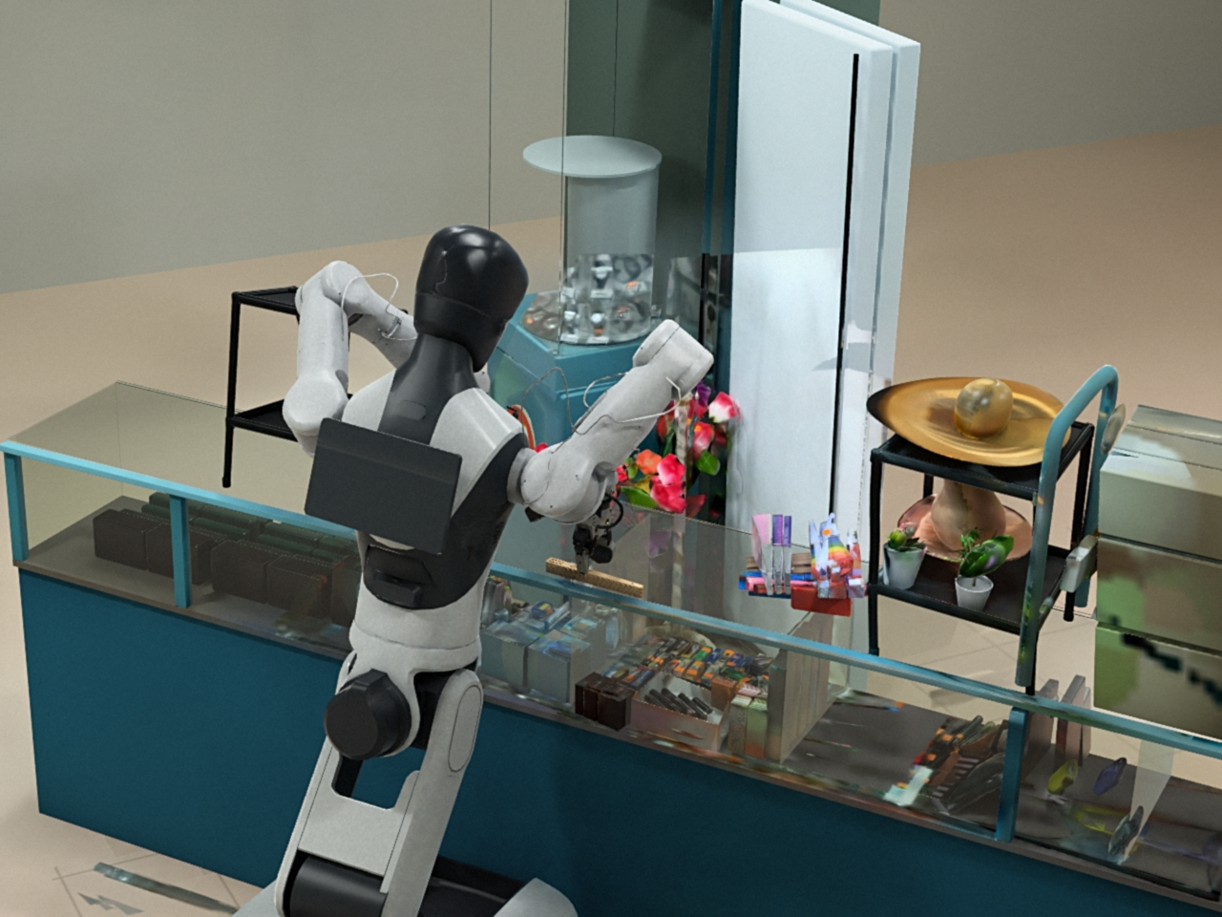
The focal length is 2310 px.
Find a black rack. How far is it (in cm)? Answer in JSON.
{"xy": [285, 296], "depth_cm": 454.5}
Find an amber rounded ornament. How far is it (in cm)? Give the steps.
Pixel: (990, 413)
Edge pixels: (984, 378), (984, 437)
Size in pixels = 437 - 378 = 59 px
Real size ≈ 10.2 cm
Depth = focal length × real size / size in pixels = 2310 × 10.2 / 59 = 399.4 cm
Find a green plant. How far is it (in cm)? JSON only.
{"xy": [982, 554], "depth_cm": 391.2}
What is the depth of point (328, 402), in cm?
406.5
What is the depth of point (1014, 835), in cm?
405.5
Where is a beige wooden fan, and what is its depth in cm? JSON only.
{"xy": [617, 585], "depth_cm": 426.6}
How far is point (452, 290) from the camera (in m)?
3.88
